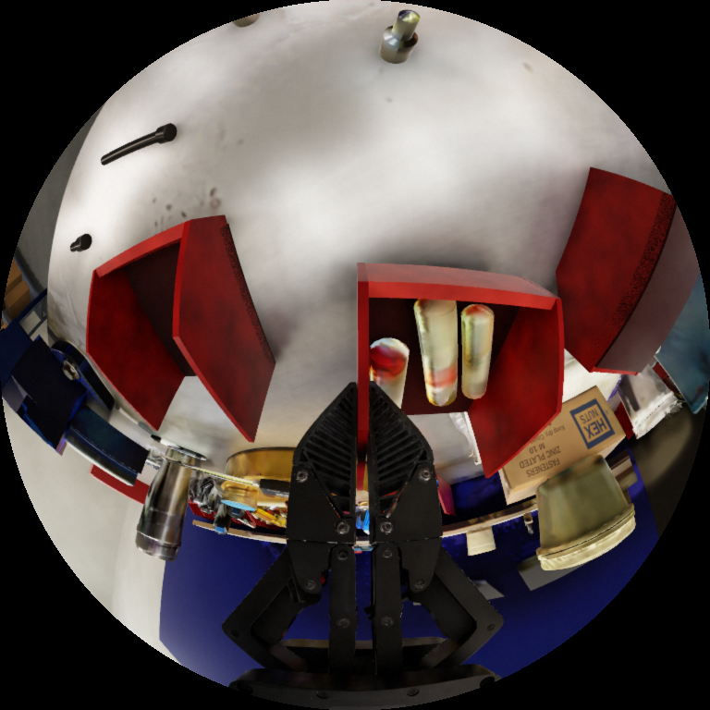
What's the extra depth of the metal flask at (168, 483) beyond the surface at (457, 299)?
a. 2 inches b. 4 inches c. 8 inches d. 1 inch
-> c
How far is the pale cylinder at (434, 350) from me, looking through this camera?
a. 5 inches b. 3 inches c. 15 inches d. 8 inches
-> a
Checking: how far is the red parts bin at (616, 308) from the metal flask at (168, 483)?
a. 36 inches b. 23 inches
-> b
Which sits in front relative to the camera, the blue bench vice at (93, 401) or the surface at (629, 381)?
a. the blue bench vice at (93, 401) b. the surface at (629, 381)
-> b
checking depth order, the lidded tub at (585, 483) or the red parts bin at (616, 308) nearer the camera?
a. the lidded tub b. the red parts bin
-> b
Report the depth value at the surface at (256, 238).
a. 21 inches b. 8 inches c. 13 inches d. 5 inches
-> d
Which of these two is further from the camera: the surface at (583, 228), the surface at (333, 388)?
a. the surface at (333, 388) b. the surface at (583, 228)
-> a
